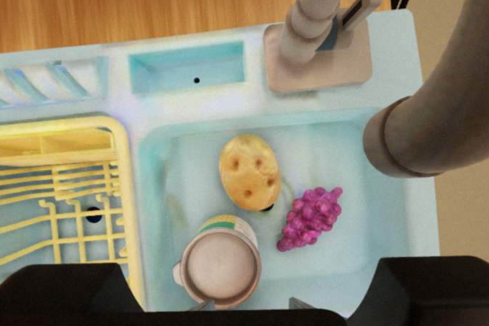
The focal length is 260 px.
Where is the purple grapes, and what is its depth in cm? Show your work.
Location: (310, 219)
Opposite edges: (291, 210), (330, 229)
Size in the image = √((330 − 291)² + (229 − 210)²) = 43 px
Actual size ≈ 3.8 cm
Depth = focal length × actual size ÷ size in the image = 260 × 3.8 ÷ 43 = 23.0 cm
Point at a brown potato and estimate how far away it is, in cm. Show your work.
Location: (252, 175)
Opposite edges: (237, 136), (262, 209)
Size in the image = √((262 − 237)² + (209 − 136)²) = 77 px
Actual size ≈ 7.0 cm
Depth = focal length × actual size ÷ size in the image = 260 × 7.0 ÷ 77 = 23.6 cm
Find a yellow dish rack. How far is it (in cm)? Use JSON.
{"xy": [48, 151], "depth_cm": 20.7}
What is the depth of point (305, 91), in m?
0.205
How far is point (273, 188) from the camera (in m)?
0.236
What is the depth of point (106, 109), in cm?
20.7
